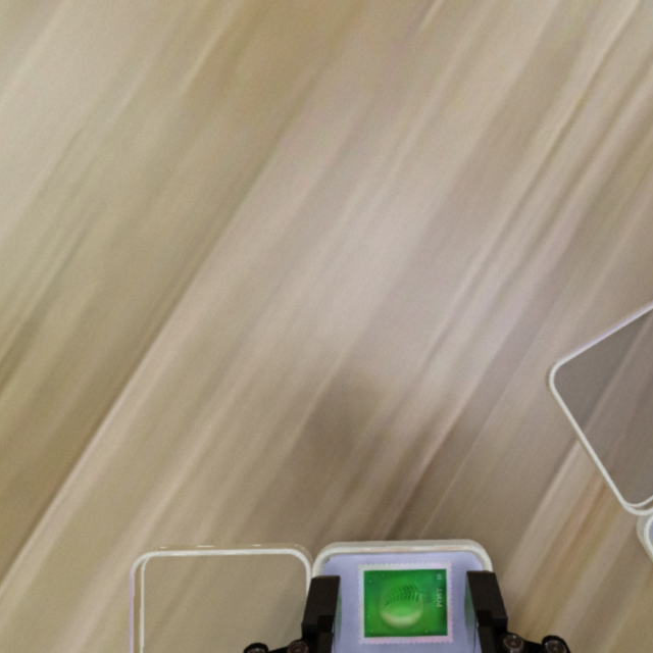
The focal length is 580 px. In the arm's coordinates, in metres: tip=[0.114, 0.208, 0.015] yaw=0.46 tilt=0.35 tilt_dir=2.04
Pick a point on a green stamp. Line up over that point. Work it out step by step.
Green stamp: pixel (399, 604)
Going straight down, the gripper lands at: (402, 574)
Error right in the image ≈ -0.001 m
Error up in the image ≈ -0.009 m
Image right, in the arm's axes = (cos(yaw), sin(yaw)) = (cos(0.46), sin(0.46)) = (0.896, 0.444)
Image up, in the arm's axes = (-sin(yaw), cos(yaw)) = (-0.444, 0.896)
Move = error right × image right + error up × image up = -0.001 × (0.896, 0.444) + (-0.009) × (-0.444, 0.896) = (0.003, -0.009) m
Goal = tip + move = (0.114, 0.208) + (0.003, -0.009) = (0.117, 0.199) m
Length of the move = √(0.003² + (-0.009)²) = 0.009 m
Already lined up (within 0.02 m)? 0.009 < 0.02, so yes
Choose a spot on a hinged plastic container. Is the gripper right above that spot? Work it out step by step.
Hinged plastic container: pixel (649, 415)
Going straight down, the gripper lands at: (402, 574)
Error right in the image ≈ 0.084 m
Error up in the image ≈ 0.049 m
Image right, in the arm's axes = (cos(yaw), sin(yaw)) = (cos(0.46), sin(0.46)) = (0.896, 0.444)
Image up, in the arm's axes = (-sin(yaw), cos(yaw)) = (-0.444, 0.896)
Move = error right × image right + error up × image up = 0.084 × (0.896, 0.444) + 0.049 × (-0.444, 0.896) = (0.054, 0.081) m
Goal = tip + move = (0.114, 0.208) + (0.054, 0.081) = (0.168, 0.289) m
Length of the move = √(0.054² + 0.081²) = 0.097 m
Lined up (within 0.02 m)? 0.097 ≥ 0.02, so no
